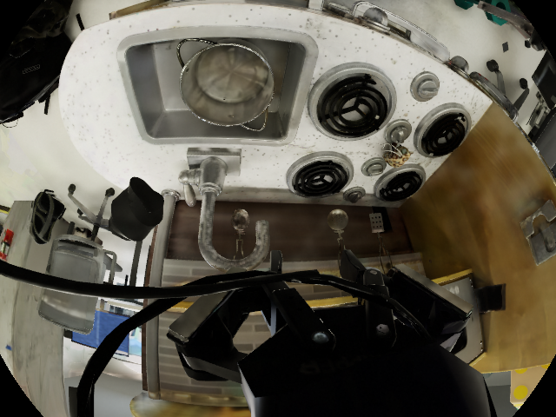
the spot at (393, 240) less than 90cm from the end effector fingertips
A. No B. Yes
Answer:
B
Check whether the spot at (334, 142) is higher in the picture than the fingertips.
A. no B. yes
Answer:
B
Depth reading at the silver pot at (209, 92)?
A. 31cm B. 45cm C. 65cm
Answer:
A
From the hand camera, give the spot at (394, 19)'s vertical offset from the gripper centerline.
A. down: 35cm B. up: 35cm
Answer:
B
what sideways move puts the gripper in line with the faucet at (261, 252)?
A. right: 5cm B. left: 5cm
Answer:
B
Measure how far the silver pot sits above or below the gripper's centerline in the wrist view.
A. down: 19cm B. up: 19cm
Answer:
B
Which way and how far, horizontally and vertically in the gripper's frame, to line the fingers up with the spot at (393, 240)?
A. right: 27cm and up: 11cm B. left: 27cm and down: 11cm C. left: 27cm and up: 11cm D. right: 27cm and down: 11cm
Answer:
D
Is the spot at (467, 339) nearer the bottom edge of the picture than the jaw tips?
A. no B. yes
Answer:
B
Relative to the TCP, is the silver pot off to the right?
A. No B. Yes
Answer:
A
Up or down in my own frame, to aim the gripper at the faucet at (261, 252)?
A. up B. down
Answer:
B
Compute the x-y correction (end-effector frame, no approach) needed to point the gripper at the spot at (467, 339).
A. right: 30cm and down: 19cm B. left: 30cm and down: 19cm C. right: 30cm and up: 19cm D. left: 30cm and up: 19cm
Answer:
A
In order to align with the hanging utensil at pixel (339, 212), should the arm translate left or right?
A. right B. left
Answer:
A
